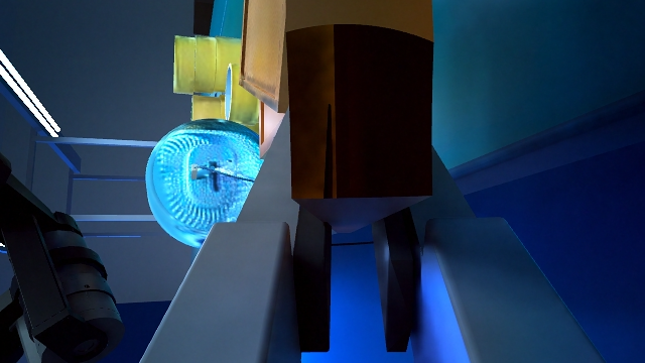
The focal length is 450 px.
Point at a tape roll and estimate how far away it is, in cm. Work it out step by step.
Location: (208, 53)
Endpoints: (204, 92), (206, 36)
Apparent size = sqrt((206 - 204)**2 + (92 - 36)**2) = 56 px
Physical size ~ 8.3 cm
Depth = focal length * physical size / apparent size = 450 * 8.3 / 56 = 66.7 cm
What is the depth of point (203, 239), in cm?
51.7
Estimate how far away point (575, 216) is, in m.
1.046
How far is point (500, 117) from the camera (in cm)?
19.2
